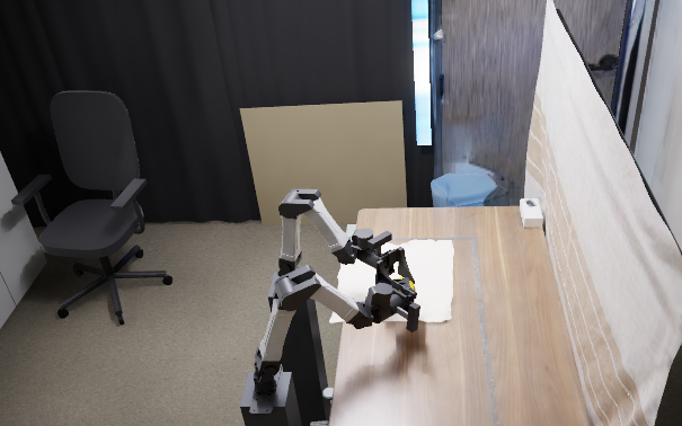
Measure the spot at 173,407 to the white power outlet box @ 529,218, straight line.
186 cm
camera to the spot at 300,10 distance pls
367 cm
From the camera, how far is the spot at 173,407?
329 cm
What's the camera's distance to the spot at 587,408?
201 cm
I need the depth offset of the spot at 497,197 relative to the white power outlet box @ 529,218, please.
114 cm
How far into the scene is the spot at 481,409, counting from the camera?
204 cm
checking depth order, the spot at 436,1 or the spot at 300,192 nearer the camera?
the spot at 300,192
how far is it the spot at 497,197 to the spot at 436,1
110 cm
